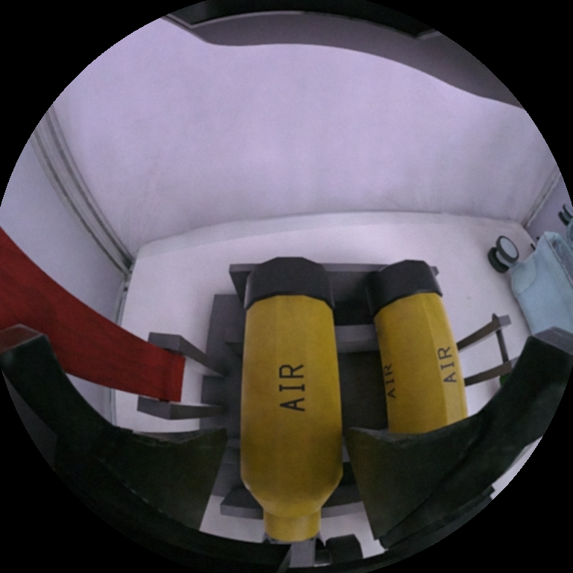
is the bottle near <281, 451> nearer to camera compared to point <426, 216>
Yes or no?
yes
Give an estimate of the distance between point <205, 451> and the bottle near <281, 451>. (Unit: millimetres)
Around 35 mm.
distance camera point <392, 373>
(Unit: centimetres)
It's 11.3 cm away.
